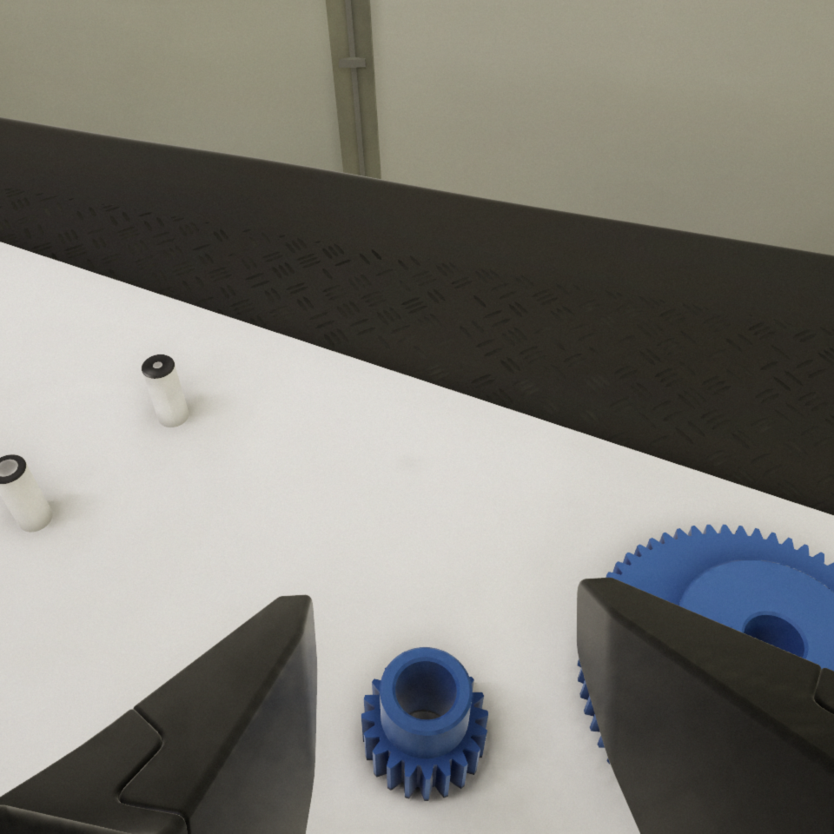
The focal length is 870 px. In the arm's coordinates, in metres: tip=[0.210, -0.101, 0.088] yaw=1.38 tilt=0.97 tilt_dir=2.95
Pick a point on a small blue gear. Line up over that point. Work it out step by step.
Small blue gear: pixel (398, 695)
Spot straight below the gripper: (435, 792)
Offset right in the image ~ -0.005 m
Offset up in the image ~ 0.012 m
Image right, in the arm's axes = (cos(yaw), sin(yaw)) = (cos(1.38), sin(1.38)) = (0.190, 0.982)
Image up, in the arm's axes = (-sin(yaw), cos(yaw)) = (-0.982, 0.190)
Move = offset right * image right + offset up * image up = -0.005 * (0.190, 0.982) + 0.012 * (-0.982, 0.190) = (-0.013, -0.003) m
New position = tip + move = (0.210, -0.101) + (-0.013, -0.003) = (0.197, -0.104) m
Length of the move = sqrt((-0.013)**2 + (-0.003)**2) = 0.013 m
Lined up before moving (within 0.02 m)? 0.013 < 0.02, so yes
